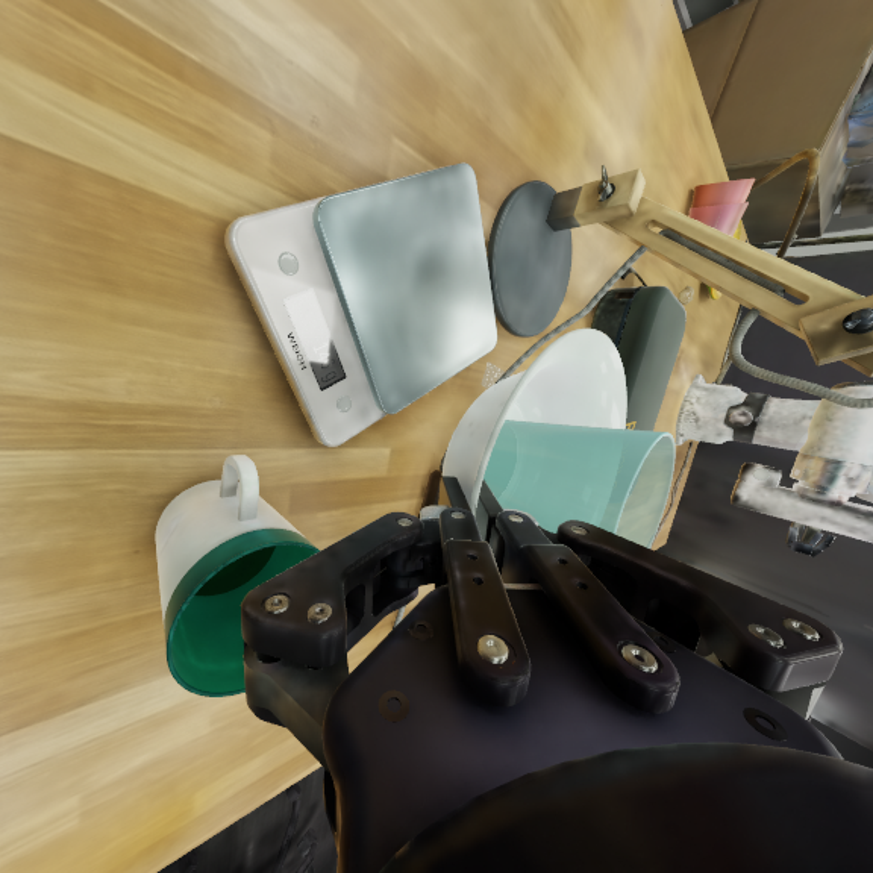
right shift needed to reach the desk lamp at (869, 344)?
yes
How much should the hand move up or down, in its own frame, to line up with the desk lamp at (869, 344)?
up by 2.7 inches
Compute the distance along the gripper's forward axis from the finger tips to the desk lamp at (869, 344).
2.3 inches
